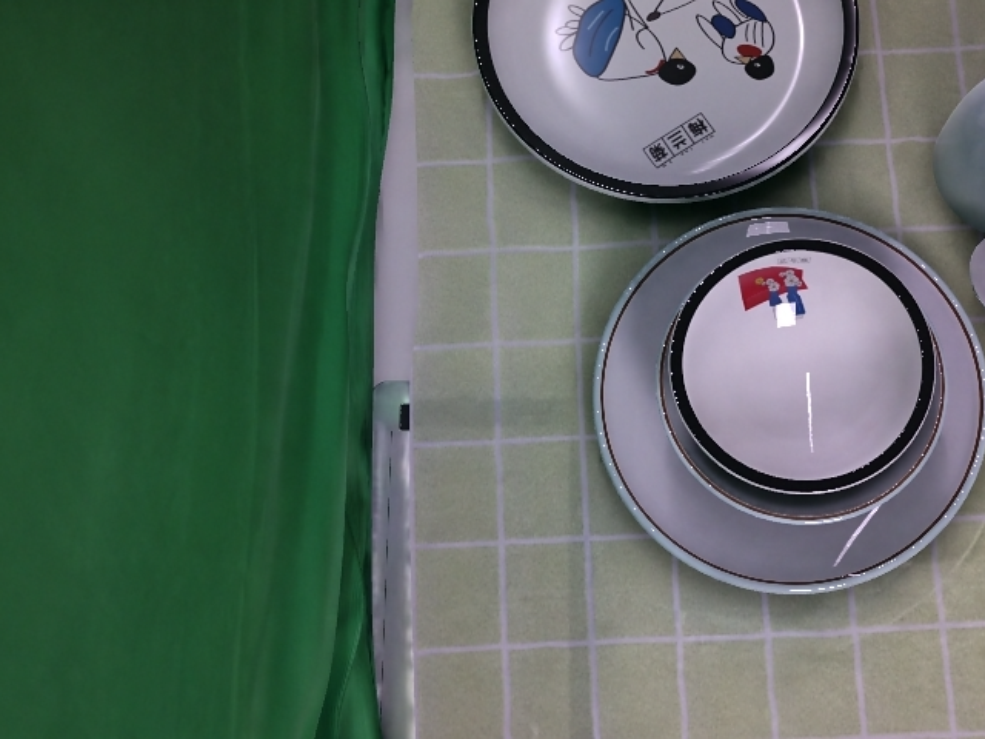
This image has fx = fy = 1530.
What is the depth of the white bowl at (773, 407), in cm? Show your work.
Real span ~ 11.4 cm
Edge pixels: (667, 366), (935, 366)
Span in the image = 935 - 667 = 268 px
Distance = focal length * real span / span in the image = 1530 * 11.4 / 268 = 65.1 cm
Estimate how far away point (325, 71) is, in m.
0.710
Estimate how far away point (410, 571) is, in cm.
69.7
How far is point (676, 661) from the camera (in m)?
0.684
